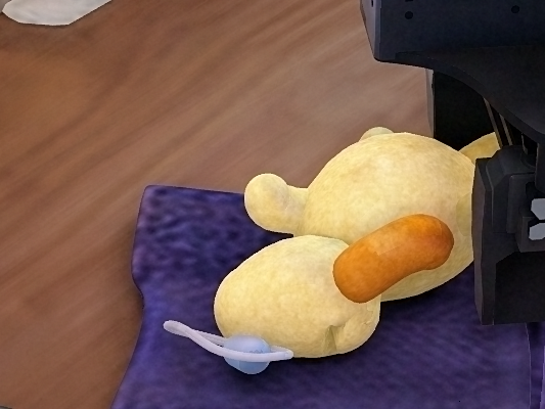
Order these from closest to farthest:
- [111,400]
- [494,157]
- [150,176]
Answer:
[494,157] < [111,400] < [150,176]

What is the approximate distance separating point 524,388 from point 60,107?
0.582 ft

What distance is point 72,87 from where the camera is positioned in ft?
2.34

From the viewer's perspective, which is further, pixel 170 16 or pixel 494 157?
pixel 170 16

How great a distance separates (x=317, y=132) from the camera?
2.281 feet

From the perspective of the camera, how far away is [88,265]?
2.114 ft

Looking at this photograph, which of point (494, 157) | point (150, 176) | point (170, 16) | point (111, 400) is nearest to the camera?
point (494, 157)

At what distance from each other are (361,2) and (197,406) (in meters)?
0.10

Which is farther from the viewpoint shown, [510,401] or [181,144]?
[181,144]

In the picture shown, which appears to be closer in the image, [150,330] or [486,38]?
[486,38]

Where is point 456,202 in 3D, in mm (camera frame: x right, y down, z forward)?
(43, 0, 600)

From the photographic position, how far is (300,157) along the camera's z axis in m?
0.69

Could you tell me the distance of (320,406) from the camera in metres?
0.58

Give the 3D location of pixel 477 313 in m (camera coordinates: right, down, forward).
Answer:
(0.049, 0.026, 0.613)

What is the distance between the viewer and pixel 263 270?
0.58 metres

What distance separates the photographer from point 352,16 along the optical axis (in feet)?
2.45

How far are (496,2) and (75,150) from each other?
0.542 ft

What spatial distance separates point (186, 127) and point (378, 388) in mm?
134

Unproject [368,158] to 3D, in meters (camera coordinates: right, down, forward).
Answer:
(0.022, -0.011, 0.601)

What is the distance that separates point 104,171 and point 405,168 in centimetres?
11.1

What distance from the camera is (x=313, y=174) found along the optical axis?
26.71 inches

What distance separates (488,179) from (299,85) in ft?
0.53

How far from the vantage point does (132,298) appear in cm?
63.3
